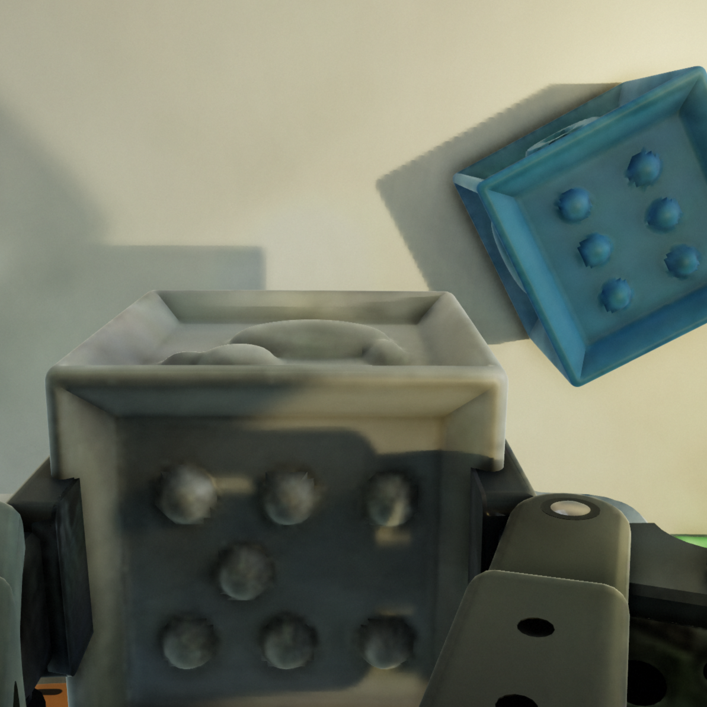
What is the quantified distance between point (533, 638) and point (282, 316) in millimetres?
97

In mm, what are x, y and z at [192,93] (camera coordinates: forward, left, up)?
(242, 45, 73)

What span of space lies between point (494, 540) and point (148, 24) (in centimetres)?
19.4

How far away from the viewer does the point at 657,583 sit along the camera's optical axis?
0.272 feet

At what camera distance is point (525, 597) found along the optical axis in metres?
0.06

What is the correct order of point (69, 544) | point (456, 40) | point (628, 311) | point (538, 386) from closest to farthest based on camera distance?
point (69, 544), point (628, 311), point (456, 40), point (538, 386)

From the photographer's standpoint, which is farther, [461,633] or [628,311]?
[628,311]

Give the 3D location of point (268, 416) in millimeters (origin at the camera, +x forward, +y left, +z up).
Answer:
(106, 10, -8)

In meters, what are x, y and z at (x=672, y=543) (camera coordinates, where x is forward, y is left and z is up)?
(0.091, -0.033, -0.020)

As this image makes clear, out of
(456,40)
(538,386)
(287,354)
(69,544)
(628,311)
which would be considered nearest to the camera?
(69,544)

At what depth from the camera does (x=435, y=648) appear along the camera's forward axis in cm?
11.4

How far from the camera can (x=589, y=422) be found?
0.27 m

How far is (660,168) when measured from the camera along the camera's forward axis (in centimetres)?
19.8

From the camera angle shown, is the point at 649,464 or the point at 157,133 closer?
the point at 157,133

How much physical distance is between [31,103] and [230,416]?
0.574 ft

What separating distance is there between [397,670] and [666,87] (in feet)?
0.46

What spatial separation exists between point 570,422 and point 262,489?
0.581 feet

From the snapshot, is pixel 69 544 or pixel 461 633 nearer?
pixel 461 633

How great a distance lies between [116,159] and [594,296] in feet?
0.45

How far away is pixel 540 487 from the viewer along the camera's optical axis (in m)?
0.27

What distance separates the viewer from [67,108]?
243 millimetres

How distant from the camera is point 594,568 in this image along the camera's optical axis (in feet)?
0.25

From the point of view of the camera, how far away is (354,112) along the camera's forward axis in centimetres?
24.4
